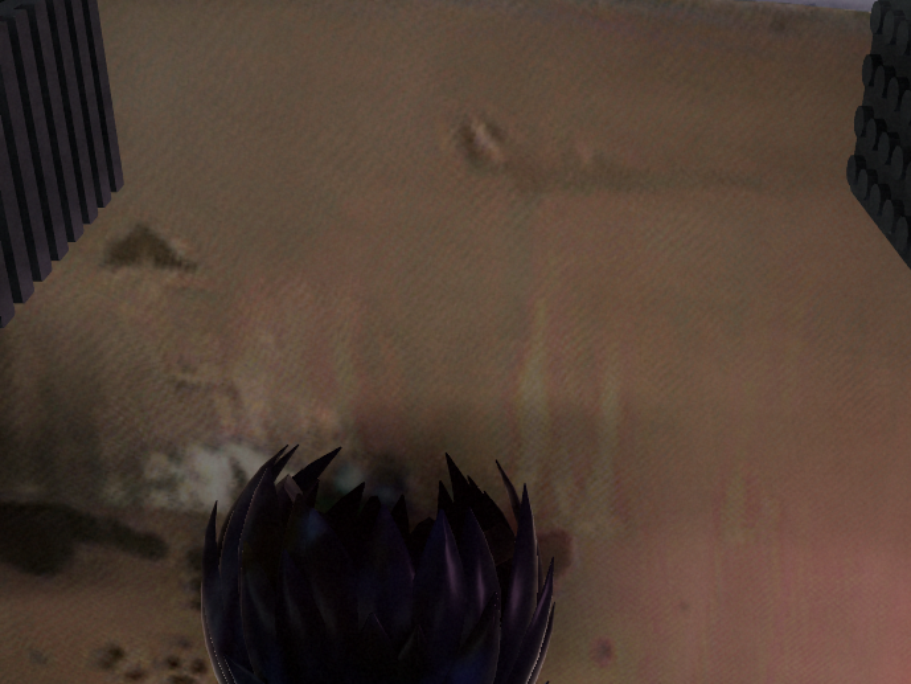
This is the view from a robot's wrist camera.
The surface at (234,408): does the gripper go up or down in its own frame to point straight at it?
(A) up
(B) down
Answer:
(B) down
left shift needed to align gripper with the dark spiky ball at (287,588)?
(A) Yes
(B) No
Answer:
(A) Yes
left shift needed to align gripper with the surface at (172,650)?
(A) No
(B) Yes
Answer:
(B) Yes
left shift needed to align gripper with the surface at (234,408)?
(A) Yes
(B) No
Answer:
(A) Yes
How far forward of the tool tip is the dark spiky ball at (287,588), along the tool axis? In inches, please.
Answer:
0.3 inches
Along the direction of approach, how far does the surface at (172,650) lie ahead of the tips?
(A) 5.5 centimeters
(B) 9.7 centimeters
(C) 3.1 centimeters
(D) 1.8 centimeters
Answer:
(A) 5.5 centimeters
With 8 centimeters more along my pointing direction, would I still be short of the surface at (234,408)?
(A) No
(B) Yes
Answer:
(A) No
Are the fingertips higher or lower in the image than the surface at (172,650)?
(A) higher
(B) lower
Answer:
(A) higher
